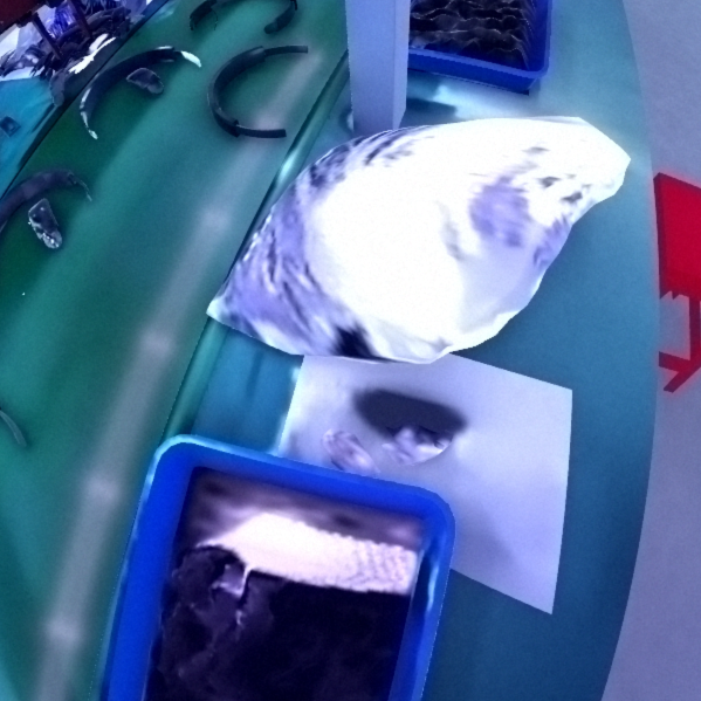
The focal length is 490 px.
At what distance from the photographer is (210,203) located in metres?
0.484

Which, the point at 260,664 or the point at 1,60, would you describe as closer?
the point at 260,664

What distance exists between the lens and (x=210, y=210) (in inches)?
18.92

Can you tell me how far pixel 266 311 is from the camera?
399 millimetres

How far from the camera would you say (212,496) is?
357 mm

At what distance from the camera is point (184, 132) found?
1.740 feet

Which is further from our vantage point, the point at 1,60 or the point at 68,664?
the point at 1,60

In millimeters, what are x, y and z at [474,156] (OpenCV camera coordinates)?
(100, -159, 366)

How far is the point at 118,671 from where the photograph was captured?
0.282 metres

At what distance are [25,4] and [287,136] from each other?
40.4 centimetres

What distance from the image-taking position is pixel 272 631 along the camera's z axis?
0.293m

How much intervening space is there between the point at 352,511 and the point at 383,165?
280mm

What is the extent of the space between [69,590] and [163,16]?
84.7 centimetres

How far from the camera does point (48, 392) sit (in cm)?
41.7

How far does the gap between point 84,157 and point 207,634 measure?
0.564 metres

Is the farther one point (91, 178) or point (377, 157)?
point (91, 178)

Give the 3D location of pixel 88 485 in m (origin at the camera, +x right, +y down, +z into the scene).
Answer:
(-0.237, 0.120, 0.382)
